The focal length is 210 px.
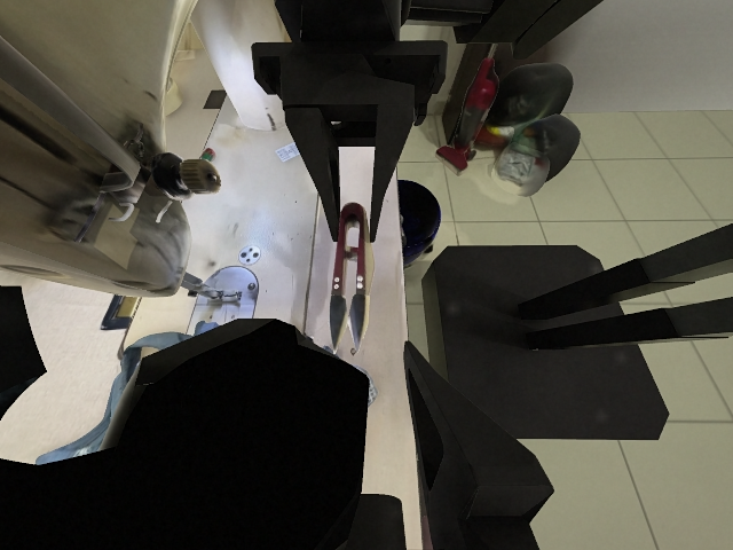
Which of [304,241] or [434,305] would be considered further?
[434,305]

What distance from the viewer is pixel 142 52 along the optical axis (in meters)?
0.11

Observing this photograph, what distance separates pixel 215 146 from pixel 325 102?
1.006 ft

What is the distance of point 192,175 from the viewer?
117 millimetres

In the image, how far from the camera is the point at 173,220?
0.478 ft

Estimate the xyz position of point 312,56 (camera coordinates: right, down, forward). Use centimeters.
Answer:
(-2.7, -10.9, 10.7)

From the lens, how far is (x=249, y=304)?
22.5cm

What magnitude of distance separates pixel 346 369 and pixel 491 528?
8.2 cm

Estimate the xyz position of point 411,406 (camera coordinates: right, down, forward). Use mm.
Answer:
(24, 68, 112)

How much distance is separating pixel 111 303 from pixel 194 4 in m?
0.28

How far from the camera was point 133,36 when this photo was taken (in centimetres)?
10.8

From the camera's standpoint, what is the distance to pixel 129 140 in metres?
0.11

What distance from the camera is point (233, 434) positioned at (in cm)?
2.0

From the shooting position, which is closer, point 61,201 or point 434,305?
point 61,201

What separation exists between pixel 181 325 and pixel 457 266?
2.532 ft

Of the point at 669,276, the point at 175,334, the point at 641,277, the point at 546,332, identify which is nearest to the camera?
the point at 175,334

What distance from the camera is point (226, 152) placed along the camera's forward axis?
31.2cm
